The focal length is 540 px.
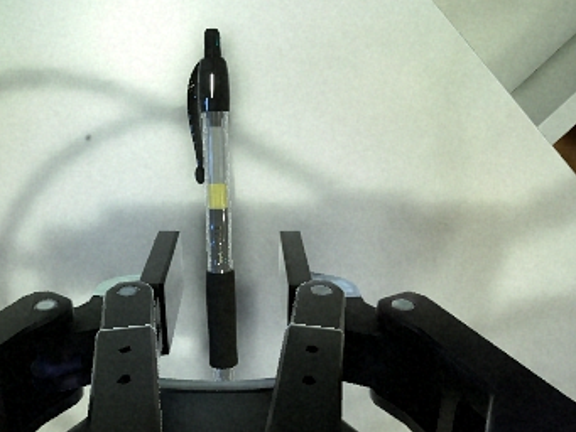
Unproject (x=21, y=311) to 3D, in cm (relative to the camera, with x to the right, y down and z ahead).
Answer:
(-6.1, 2.2, 11.8)

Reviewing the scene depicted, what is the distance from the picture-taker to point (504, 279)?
22.4cm

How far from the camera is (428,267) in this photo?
220 mm

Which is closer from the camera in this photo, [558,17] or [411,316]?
[411,316]

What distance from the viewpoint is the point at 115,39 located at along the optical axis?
0.643 ft

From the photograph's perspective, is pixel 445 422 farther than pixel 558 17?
No

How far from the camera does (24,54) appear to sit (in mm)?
193

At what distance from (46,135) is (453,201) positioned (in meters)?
0.159

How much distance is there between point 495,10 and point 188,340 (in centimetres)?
27.8

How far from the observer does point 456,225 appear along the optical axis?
219mm

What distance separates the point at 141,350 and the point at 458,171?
0.508ft

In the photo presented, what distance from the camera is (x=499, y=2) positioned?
0.348m

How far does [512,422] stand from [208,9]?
0.166 metres

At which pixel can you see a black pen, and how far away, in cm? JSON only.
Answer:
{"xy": [211, 149], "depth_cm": 19.5}

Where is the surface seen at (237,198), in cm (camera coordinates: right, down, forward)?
(-2.0, -0.7, 20.9)

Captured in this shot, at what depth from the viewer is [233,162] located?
20.7cm

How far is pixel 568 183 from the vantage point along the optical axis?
0.221 meters

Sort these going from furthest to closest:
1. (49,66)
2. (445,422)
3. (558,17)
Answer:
(558,17), (49,66), (445,422)
